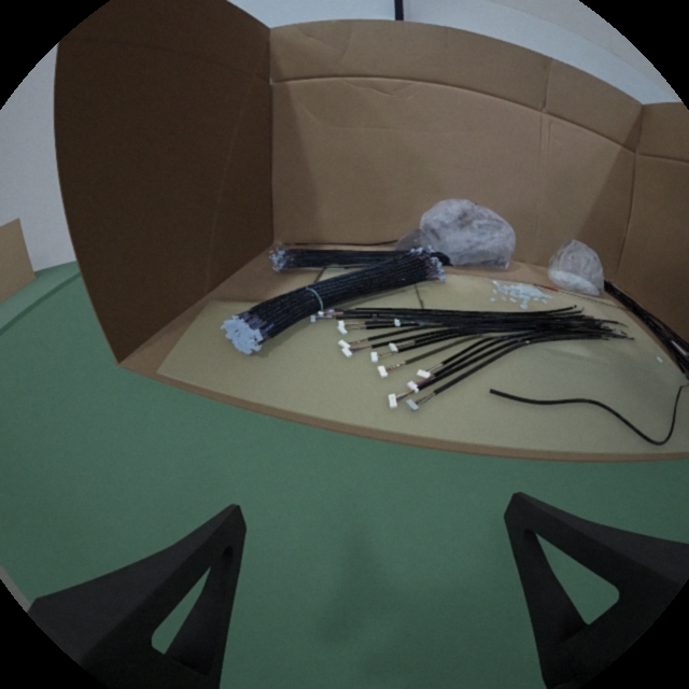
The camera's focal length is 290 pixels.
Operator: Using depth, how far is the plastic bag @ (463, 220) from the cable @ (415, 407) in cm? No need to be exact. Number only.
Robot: 49
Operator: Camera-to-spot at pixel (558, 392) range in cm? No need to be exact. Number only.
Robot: 27
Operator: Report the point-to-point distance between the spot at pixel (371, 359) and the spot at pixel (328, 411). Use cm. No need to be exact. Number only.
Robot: 9
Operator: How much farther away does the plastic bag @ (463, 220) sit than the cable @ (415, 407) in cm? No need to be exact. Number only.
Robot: 30
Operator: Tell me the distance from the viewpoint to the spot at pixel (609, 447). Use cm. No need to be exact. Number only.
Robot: 20
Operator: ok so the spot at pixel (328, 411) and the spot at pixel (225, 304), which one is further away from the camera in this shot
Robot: spot at pixel (225, 304)
